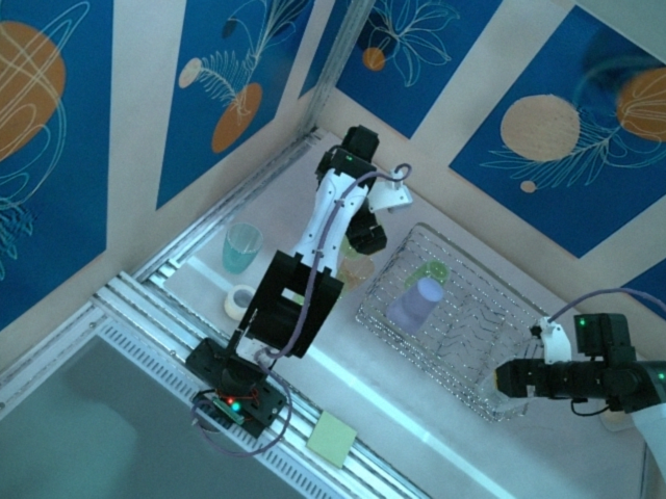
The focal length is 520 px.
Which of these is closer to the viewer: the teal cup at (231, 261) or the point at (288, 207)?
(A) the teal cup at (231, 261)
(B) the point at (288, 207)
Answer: (A)
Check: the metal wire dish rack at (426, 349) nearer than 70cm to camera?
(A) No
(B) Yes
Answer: (A)
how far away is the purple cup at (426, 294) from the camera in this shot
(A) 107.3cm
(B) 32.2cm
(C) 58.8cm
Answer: (A)
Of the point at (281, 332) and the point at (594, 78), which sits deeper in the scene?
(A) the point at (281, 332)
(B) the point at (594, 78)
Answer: (B)
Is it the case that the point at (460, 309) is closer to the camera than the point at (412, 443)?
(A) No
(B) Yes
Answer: (A)
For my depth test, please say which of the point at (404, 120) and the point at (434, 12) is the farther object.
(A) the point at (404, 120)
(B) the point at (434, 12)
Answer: (A)
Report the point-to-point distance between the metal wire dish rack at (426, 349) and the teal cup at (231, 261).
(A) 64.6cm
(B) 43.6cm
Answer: (B)
